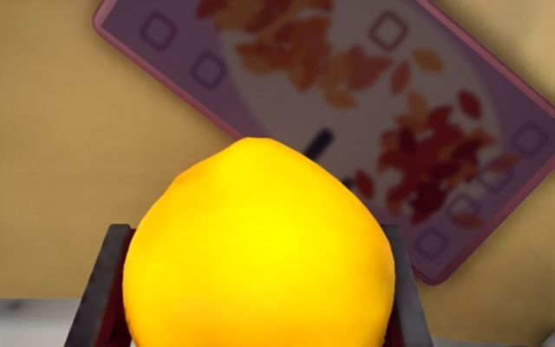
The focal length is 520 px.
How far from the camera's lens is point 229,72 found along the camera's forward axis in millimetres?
185

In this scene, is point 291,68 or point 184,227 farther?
point 291,68

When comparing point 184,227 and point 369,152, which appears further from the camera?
point 369,152

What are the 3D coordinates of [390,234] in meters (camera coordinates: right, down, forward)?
(0.028, 0.015, 0.131)

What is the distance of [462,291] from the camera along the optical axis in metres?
0.208

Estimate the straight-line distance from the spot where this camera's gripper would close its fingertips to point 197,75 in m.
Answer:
0.075

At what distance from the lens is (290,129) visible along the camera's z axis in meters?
0.189

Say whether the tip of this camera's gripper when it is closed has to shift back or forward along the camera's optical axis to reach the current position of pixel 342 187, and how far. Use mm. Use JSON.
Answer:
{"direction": "back", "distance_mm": 19}

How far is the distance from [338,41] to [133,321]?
11.5 centimetres

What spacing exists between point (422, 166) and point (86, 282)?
0.144 metres

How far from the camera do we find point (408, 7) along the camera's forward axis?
0.580 feet

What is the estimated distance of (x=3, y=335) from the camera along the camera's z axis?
215 mm

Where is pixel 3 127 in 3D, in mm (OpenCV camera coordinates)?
(-104, -18, 200)

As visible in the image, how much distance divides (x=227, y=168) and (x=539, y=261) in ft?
0.482

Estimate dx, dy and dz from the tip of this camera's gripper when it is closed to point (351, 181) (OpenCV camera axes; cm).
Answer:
(3.3, -1.7, 5.4)

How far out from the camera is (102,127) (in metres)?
0.201

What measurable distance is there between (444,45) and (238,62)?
7.1cm

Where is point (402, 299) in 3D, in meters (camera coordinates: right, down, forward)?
(0.028, 0.028, 0.116)

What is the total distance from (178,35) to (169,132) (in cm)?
3.7

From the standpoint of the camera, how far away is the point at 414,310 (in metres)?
0.114

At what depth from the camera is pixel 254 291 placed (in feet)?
0.335

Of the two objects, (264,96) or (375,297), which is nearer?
(375,297)

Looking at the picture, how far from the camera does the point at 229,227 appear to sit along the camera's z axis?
0.107 metres

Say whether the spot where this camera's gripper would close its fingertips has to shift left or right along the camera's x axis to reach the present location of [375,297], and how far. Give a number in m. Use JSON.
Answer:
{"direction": "right", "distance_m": 0.026}

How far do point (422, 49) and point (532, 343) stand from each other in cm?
12.8
